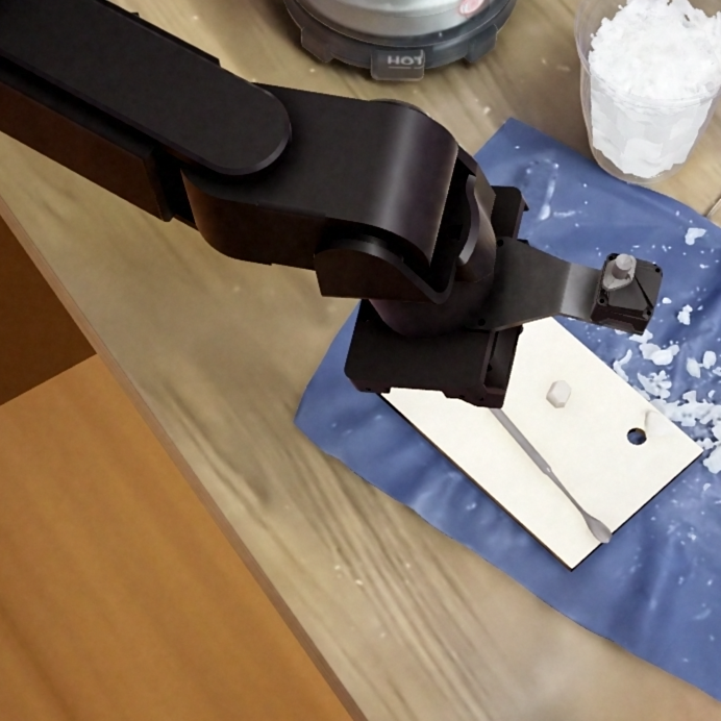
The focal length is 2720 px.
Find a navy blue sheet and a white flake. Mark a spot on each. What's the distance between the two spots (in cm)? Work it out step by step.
Navy blue sheet: at (660, 585), depth ~ 138.8 cm
White flake: at (648, 349), depth ~ 145.6 cm
Difference across the image ~ 11.9 cm
Depth difference = 145.6 - 138.8 = 6.8 cm
Distance = sqrt(difference across the image**2 + depth difference**2) = sqrt(11.9**2 + 6.8**2) = 13.7 cm
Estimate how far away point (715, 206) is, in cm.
150.6
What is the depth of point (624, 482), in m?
1.412
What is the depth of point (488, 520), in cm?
140.6
